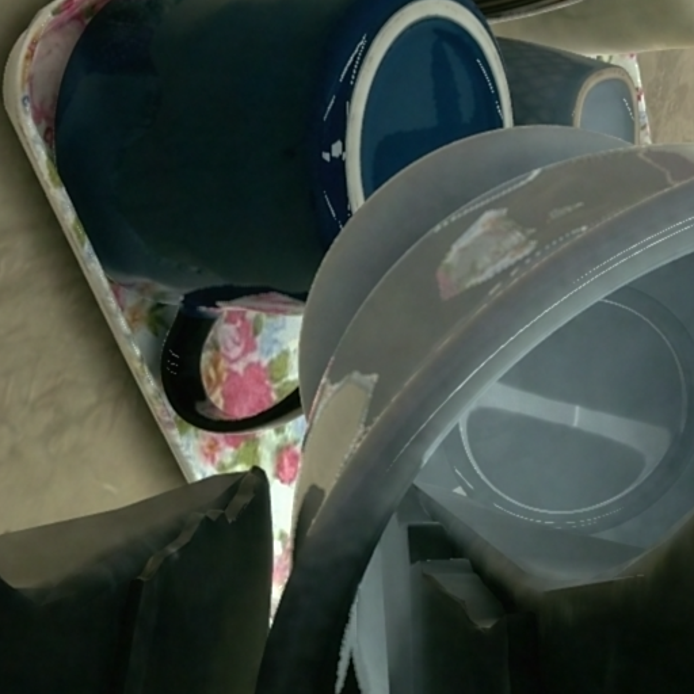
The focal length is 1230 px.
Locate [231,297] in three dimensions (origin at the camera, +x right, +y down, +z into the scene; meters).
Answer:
(-0.029, -0.012, 0.303)

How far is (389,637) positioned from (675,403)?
6.6 cm

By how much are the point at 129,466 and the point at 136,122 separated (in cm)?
10.6

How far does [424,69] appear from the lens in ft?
0.931

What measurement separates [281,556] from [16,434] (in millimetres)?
115

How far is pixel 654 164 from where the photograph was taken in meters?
0.098

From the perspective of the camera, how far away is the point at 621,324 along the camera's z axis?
153 mm

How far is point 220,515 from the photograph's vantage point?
0.077 metres

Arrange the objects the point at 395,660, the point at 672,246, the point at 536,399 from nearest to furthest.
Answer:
the point at 672,246
the point at 395,660
the point at 536,399

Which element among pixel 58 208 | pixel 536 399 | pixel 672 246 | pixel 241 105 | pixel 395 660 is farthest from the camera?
pixel 58 208

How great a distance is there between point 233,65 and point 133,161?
0.117ft

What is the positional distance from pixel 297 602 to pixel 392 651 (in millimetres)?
28

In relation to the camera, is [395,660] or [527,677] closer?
[527,677]

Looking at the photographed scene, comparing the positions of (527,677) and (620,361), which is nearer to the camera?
(527,677)

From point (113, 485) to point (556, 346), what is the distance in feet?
0.701

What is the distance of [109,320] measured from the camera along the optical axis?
12.66 inches

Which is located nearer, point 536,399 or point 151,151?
point 536,399

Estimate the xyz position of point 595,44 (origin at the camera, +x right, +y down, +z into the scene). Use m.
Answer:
(0.087, -0.106, 0.429)

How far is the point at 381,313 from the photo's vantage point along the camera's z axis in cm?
10.8

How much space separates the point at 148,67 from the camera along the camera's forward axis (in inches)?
11.30

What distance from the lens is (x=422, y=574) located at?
0.222 ft

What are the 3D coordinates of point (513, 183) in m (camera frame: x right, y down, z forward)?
(0.016, -0.015, 0.116)

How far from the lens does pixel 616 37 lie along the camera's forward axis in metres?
0.421
